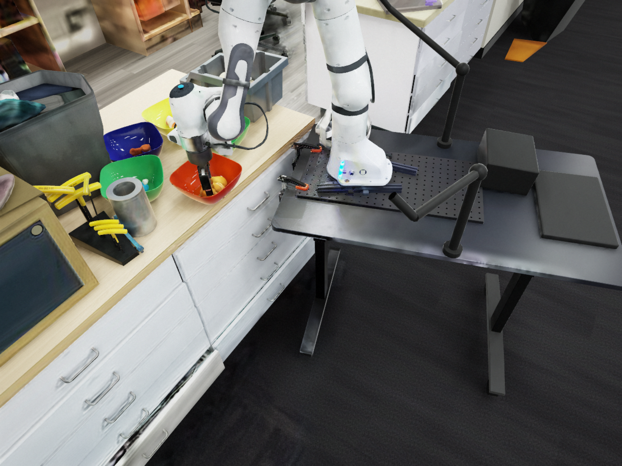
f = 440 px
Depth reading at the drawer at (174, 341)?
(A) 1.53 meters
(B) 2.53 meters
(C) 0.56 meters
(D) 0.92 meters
(A)
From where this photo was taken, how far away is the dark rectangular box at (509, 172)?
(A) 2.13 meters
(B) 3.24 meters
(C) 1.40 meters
(C)
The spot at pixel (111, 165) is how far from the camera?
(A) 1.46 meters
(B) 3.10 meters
(A)
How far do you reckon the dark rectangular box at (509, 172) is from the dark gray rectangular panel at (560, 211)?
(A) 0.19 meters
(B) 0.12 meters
(A)
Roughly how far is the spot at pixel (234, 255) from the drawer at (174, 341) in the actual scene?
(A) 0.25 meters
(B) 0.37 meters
(B)
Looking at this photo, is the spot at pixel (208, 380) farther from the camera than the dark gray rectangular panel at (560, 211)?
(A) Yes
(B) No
(A)
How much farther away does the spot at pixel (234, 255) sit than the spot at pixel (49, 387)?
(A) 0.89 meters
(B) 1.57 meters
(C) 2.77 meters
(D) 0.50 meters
(D)
